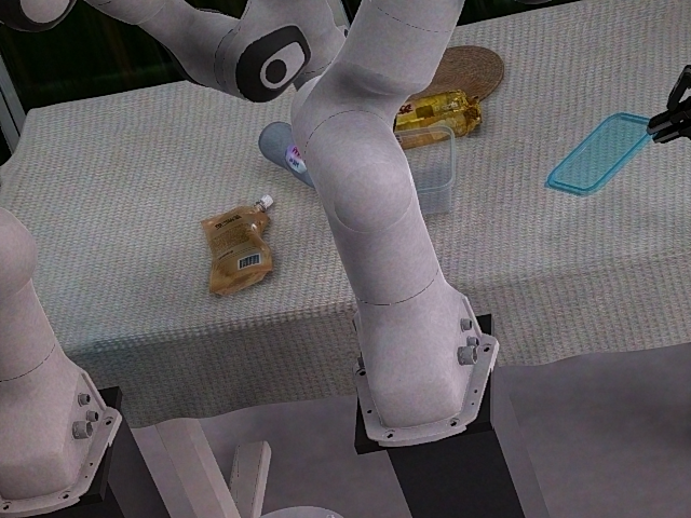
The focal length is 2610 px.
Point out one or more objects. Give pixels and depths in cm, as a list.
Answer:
- translucent blue rounded rectangle [592, 171]: 333.1 cm
- brown spouted pouch [229, 253]: 353.4 cm

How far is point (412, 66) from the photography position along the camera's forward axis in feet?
9.725

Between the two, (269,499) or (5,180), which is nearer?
(5,180)

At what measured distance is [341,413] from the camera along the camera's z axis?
4387 millimetres

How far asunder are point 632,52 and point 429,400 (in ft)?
2.529

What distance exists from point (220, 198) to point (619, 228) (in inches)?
24.39

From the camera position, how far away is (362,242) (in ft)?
10.054

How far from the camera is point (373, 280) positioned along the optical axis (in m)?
3.119

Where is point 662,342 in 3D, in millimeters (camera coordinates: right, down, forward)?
(411, 108, 3384)

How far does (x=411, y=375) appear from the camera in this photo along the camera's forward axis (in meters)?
3.134

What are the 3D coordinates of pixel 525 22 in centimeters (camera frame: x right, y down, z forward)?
(26.3, -34.6, 381.3)

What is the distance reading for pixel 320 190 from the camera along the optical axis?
3.004 metres

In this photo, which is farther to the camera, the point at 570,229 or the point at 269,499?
the point at 269,499

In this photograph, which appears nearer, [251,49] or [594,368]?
[251,49]

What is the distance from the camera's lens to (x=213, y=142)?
3804mm

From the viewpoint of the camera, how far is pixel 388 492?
13.779 feet

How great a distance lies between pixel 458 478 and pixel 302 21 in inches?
24.20

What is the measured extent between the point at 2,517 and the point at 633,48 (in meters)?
1.120
